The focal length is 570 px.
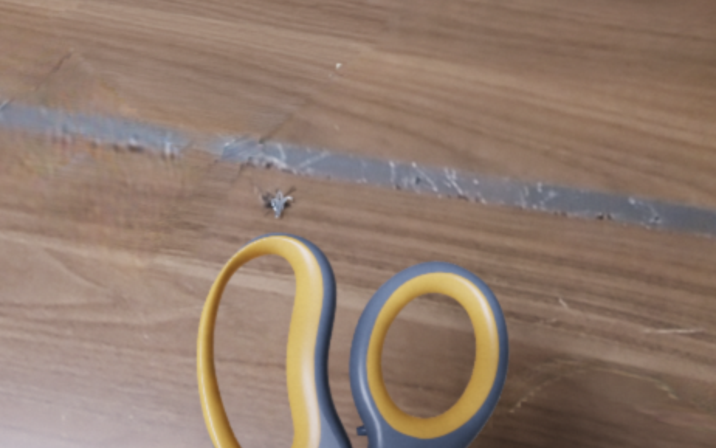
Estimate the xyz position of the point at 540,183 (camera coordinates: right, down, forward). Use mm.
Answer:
(105, -24, 342)

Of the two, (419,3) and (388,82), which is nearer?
(388,82)

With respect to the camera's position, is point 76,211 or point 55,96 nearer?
point 76,211

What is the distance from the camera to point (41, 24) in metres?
0.370

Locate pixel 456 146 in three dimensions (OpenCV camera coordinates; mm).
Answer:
(58, -47, 349)

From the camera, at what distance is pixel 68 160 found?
0.327 metres

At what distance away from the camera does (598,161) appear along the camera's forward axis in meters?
0.351

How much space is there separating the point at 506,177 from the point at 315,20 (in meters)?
0.166

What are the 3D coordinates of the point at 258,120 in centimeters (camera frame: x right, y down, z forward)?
(-6.3, -6.4, 34.8)

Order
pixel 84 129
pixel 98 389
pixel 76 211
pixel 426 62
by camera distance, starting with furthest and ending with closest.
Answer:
pixel 426 62, pixel 84 129, pixel 76 211, pixel 98 389

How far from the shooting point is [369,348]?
0.156 m

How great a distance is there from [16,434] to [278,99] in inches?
9.13

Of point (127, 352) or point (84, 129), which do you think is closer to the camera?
point (127, 352)

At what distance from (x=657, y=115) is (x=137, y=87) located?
32.6 cm

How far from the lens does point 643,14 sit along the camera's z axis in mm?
404

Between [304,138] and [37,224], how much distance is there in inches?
6.33

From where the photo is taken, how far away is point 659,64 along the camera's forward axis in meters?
0.386

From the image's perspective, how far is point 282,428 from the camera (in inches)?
10.76

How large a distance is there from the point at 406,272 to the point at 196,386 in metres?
0.162

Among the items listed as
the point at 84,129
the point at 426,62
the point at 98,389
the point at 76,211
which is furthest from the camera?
the point at 426,62

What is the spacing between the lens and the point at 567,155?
35.1cm

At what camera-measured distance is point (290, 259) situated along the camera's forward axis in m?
0.166

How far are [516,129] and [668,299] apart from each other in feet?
0.412
